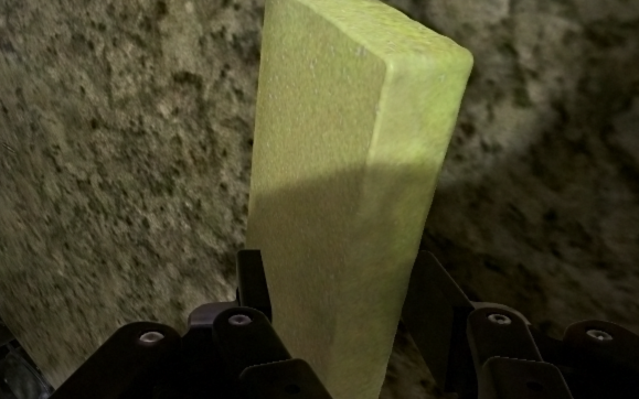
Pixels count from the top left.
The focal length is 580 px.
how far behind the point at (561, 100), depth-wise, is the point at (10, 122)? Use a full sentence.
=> The difference in camera distance, the point at (10, 122) minus the point at (561, 100), is 23.3 cm.
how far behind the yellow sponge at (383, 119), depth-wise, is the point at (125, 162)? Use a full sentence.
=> The difference in camera distance, the point at (125, 162) minus the yellow sponge at (383, 119), is 16.9 cm.
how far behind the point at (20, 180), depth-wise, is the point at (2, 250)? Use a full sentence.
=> The difference in camera distance, the point at (2, 250) minus the point at (20, 180), is 8.9 cm.
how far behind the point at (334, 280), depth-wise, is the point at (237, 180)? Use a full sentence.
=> The difference in camera distance, the point at (237, 180) minus the point at (334, 280), is 8.5 cm.
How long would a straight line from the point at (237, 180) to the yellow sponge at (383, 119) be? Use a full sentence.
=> The direct distance between the point at (237, 180) and the yellow sponge at (383, 119) works out to 12.3 cm.
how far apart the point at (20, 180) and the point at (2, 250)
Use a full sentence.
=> A straight line from the point at (20, 180) to the point at (2, 250) would be 12.5 cm long.
